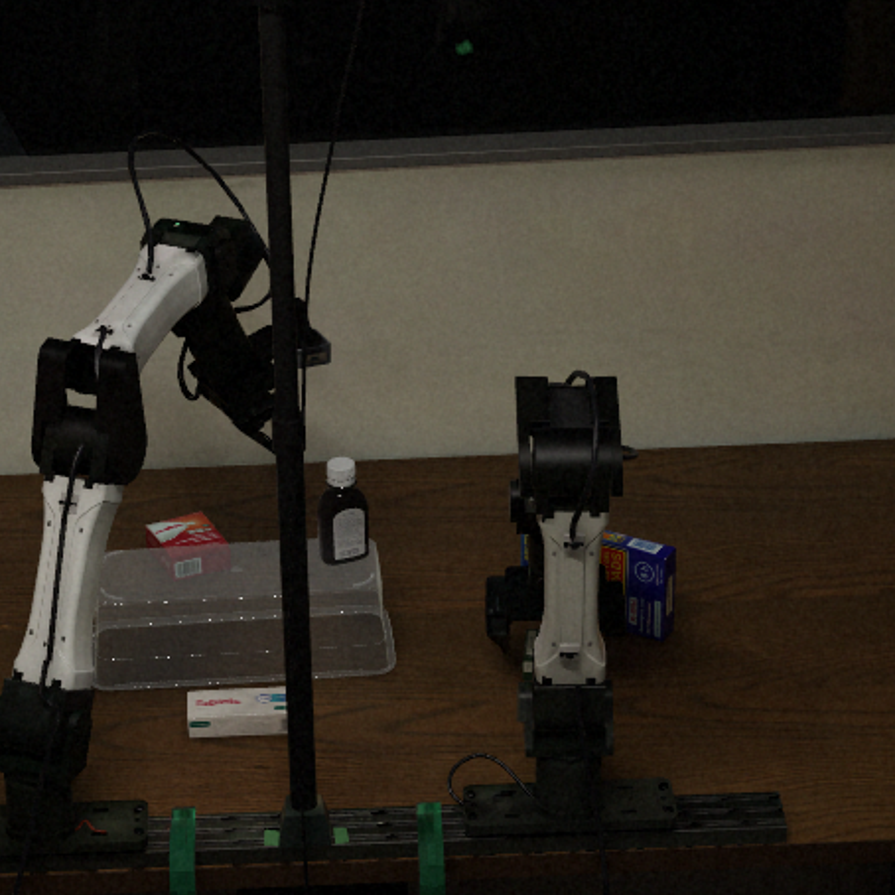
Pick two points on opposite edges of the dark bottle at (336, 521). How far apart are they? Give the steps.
Actual size ≈ 5.3 cm
Endpoints: (317, 521), (368, 521)
Size in the image = 368 − 317 = 51 px
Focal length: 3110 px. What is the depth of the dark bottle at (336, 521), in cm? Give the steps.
Distance from the camera = focal length × actual size ÷ size in the image = 3110 × 5.3 ÷ 51 = 323.2 cm
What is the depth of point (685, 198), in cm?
350.0
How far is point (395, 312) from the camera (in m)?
3.558
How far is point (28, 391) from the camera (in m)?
3.595
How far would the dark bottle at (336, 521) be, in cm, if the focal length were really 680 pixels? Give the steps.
Distance from the camera = focal length × actual size ÷ size in the image = 680 × 5.3 ÷ 51 = 70.7 cm
